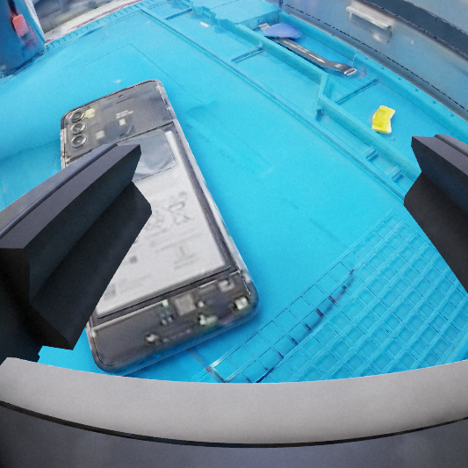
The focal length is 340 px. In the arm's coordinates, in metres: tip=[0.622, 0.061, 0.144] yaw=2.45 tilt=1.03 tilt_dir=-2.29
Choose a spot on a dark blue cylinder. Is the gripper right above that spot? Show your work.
Dark blue cylinder: at (3, 37)
Where the gripper would land: (273, 244)
Gap right in the image ≈ -0.237 m
Gap up in the image ≈ 0.179 m
Image right, in the arm's axes = (cos(yaw), sin(yaw)) = (cos(2.45), sin(2.45)) = (-0.770, 0.638)
Image up, in the arm's axes = (-sin(yaw), cos(yaw)) = (-0.638, -0.770)
Move = gap right · image right + gap up · image up = -0.237 · (-0.770, 0.638) + 0.179 · (-0.638, -0.770) = (0.068, -0.289) m
Target = tip + move = (0.622, 0.061) + (0.068, -0.289) = (0.690, -0.228) m
Distance to move = √(0.068² + (-0.289)²) = 0.297 m
Lined up (within 0.02 m)? 0.297 ≥ 0.02, so no
